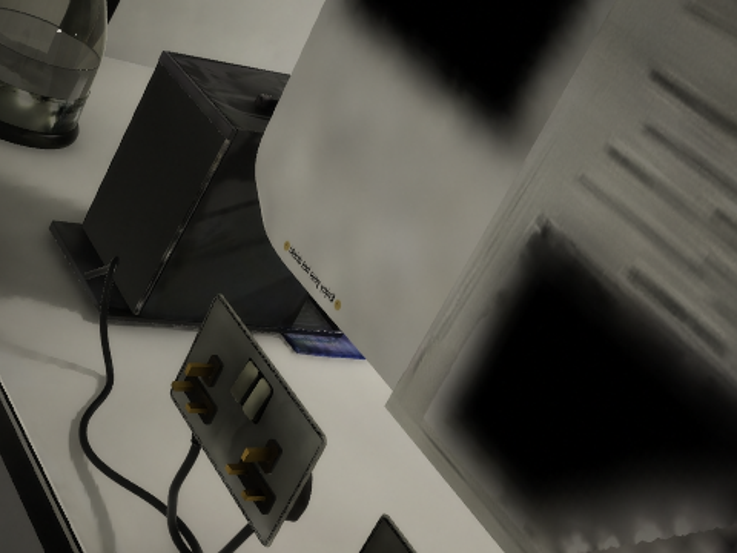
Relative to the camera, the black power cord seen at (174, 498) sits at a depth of 78.1 cm.
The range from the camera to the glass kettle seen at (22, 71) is 133.5 cm.
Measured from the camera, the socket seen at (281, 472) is 66.0 cm away.
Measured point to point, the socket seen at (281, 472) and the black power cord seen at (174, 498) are 15.3 cm apart.
